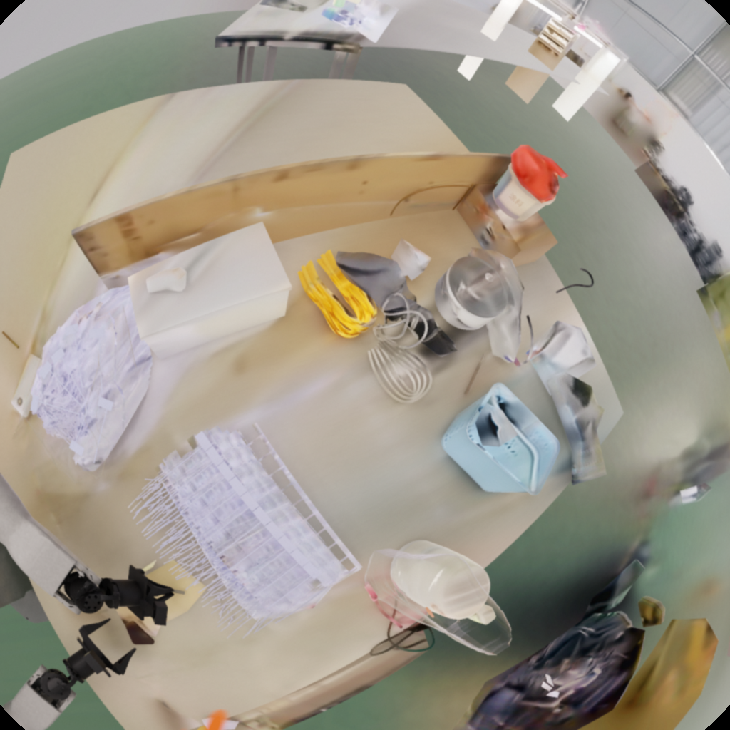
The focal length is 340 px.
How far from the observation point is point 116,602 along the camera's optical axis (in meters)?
0.402

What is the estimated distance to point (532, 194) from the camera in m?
0.883

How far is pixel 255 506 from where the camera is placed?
626mm

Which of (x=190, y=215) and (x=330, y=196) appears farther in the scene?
(x=330, y=196)

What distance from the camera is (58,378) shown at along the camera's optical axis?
0.551 metres

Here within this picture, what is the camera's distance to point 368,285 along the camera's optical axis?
867 mm

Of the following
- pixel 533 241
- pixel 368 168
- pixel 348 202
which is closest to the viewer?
pixel 368 168

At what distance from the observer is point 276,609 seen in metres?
0.577

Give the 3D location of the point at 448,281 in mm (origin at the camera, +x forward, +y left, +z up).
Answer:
(905, -229, 227)

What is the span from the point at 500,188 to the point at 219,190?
0.885 meters

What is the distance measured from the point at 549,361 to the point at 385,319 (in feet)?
1.890

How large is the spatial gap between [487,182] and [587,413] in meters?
0.864

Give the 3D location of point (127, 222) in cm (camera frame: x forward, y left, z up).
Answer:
(54.6, 48.8, 29.4)

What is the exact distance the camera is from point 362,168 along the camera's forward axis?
763 mm

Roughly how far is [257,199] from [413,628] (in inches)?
43.57

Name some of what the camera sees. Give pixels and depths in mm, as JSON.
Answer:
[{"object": "light blue plastic basket", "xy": [499, 470], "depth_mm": 827}, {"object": "yellow rope coil", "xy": [333, 306], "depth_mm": 857}, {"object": "round pot", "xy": [475, 283], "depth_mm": 883}]

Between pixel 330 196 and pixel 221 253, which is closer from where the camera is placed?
pixel 221 253

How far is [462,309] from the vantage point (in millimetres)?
900
